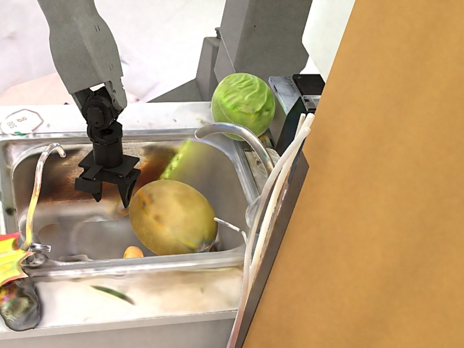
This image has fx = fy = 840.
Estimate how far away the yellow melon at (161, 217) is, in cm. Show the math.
Physical span: about 18.0 cm
Opposite edges: (130, 220), (215, 213)
Apparent span = sqrt((215 - 130)^2 + (220 - 213)^2) = 85 px
Depth = focal length * physical span / apparent span = 840 * 18.0 / 85 = 177.9 cm
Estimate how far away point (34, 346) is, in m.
1.487
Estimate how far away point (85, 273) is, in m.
1.513
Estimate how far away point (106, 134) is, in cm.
161.8
